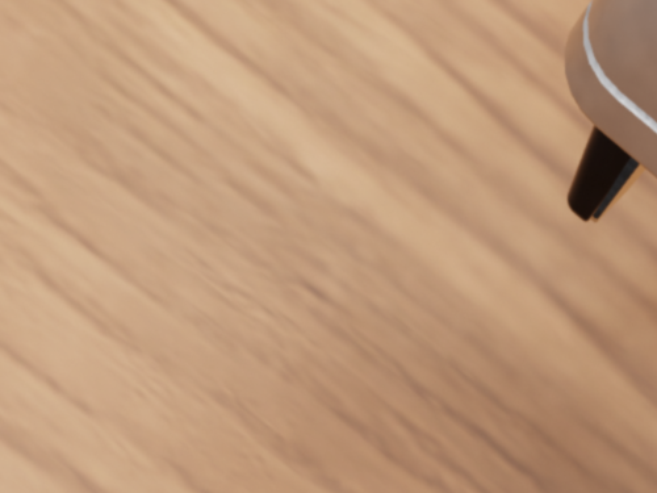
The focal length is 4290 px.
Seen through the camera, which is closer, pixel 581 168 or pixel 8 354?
pixel 581 168

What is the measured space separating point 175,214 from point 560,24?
57 millimetres

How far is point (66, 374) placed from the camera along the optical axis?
1.790 ft

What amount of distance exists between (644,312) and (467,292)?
0.075ft

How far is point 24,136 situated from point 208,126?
0.024 meters

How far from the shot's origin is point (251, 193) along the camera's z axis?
55.4cm

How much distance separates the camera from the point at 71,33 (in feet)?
1.844

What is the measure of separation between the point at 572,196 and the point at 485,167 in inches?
3.38

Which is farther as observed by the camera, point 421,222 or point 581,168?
point 421,222

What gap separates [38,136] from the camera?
0.557 metres

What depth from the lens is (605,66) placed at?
0.364m

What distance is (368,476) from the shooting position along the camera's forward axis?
0.540 meters

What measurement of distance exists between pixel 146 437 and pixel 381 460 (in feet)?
0.098

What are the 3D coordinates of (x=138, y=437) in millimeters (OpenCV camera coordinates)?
(-24, 24, 543)

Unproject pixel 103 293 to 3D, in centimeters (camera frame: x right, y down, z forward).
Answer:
(-2.9, 0.6, 54.9)

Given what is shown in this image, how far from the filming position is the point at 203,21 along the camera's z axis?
56.2 centimetres

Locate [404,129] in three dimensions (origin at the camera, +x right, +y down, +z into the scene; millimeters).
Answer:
(10, -15, 557)

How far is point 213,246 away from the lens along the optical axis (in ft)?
1.809

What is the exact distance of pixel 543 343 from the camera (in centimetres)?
54.6

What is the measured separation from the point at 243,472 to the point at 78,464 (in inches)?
0.82

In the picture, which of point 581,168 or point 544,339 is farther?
point 544,339
